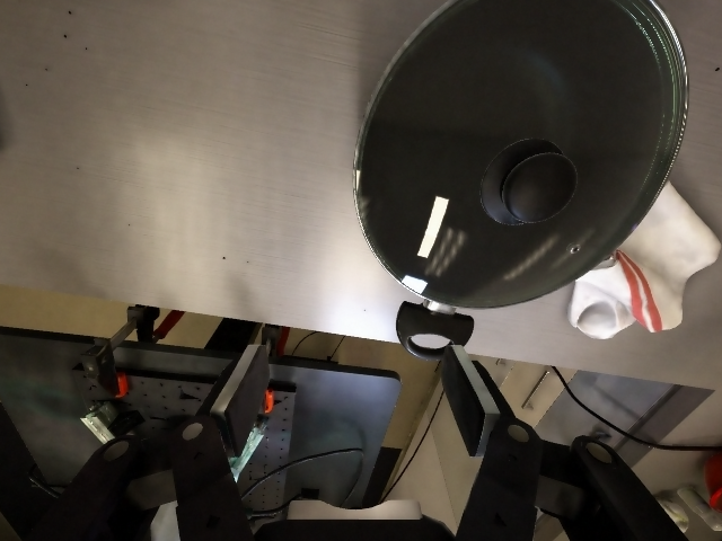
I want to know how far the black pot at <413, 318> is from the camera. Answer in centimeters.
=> Roughly 28.7 cm from the viewpoint.
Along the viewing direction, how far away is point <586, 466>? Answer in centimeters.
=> The camera is 7.3 cm from point <586, 466>.
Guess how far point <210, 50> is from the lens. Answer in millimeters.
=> It's 265 mm away.
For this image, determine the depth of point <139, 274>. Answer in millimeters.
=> Depth: 370 mm.
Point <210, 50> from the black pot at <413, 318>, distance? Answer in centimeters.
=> approx 33.1 cm
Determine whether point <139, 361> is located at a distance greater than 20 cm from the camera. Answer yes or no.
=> Yes
